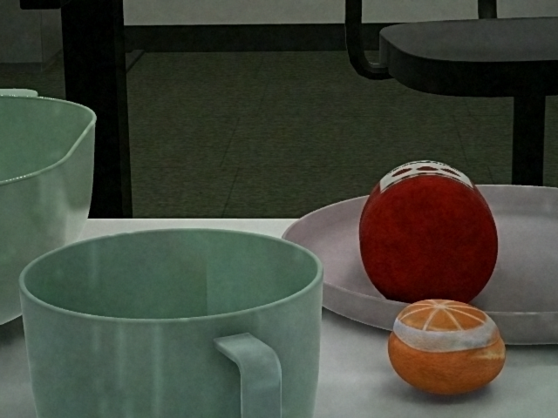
Prompt: Do you think the spot at pixel [211, 354] or the orange at [466, 349] is closer to the camera?
Response: spot at pixel [211, 354]

Prompt: What's the spatial distance between the spot at pixel [517, 79] and the orange at [466, 349]? Give it in mm. Number only.
Response: 1579

Prompt: Give me the range from the camera to the spot at pixel [64, 398]. Give it in mm. Number only.
Response: 588

